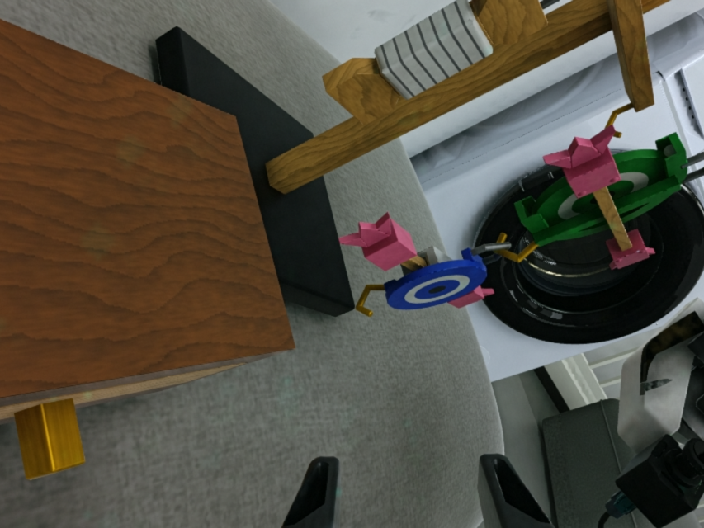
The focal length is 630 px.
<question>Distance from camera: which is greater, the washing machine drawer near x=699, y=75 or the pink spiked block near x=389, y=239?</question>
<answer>The washing machine drawer lies farther out.</answer>
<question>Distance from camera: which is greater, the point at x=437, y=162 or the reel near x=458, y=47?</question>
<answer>The point at x=437, y=162 lies farther out.</answer>
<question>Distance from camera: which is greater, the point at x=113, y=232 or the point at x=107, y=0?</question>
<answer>The point at x=107, y=0 lies farther out.</answer>
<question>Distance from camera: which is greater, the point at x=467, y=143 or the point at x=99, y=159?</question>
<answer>The point at x=467, y=143 lies farther out.</answer>
